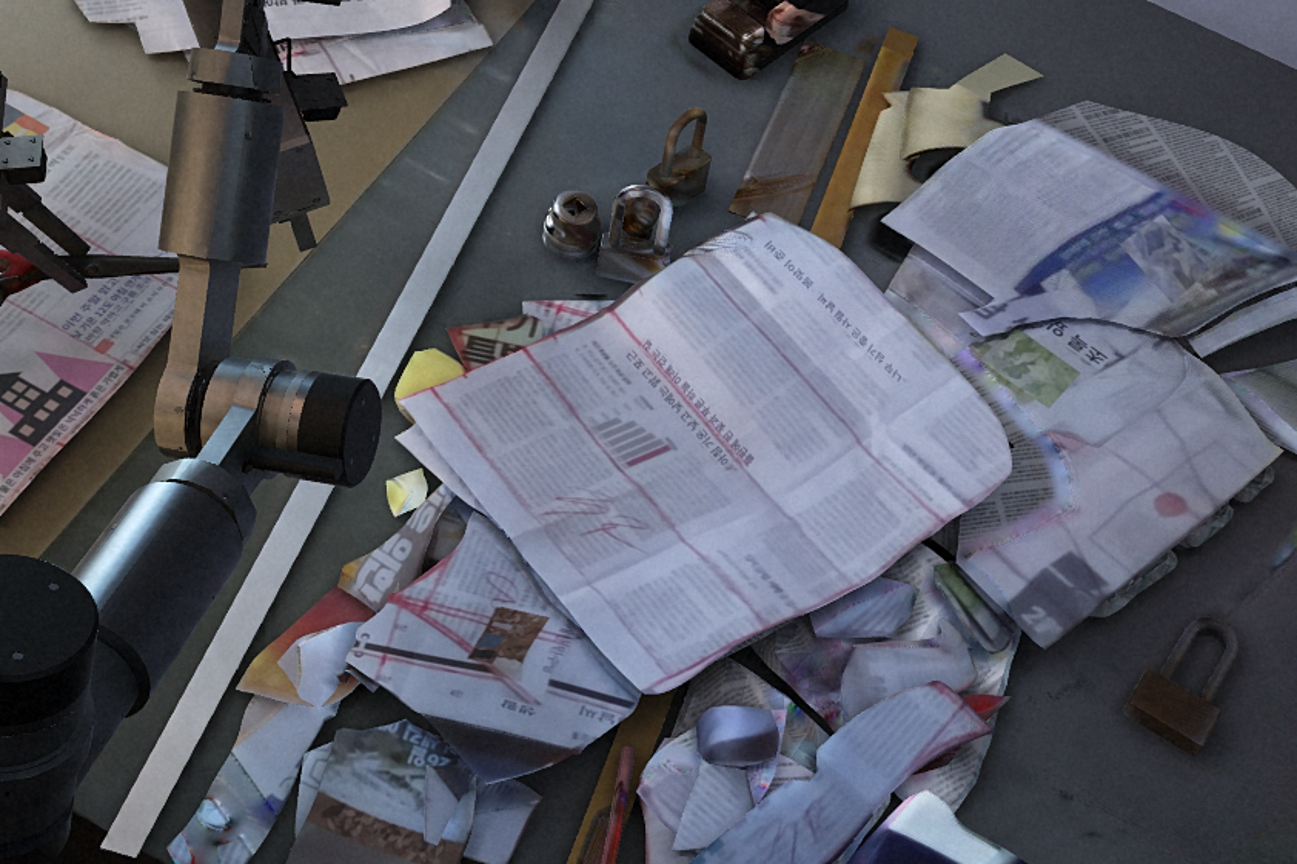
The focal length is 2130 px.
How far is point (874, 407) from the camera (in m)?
1.534
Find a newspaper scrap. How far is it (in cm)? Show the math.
Position in the image: (1060, 550)
Edge pixels: (1062, 436), (1161, 556)
Span in pixels = sqrt((1161 - 1062)^2 + (556 - 436)^2) = 156 px
True span: about 11.9 cm
Distance from the camera = focal length * true span / span in pixels = 2130 * 11.9 / 156 = 162.5 cm
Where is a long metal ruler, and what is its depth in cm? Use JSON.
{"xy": [253, 612], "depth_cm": 141.7}
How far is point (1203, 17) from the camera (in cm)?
191.0
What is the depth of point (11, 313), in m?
1.514
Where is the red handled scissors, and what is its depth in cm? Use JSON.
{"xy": [91, 264], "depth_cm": 146.3}
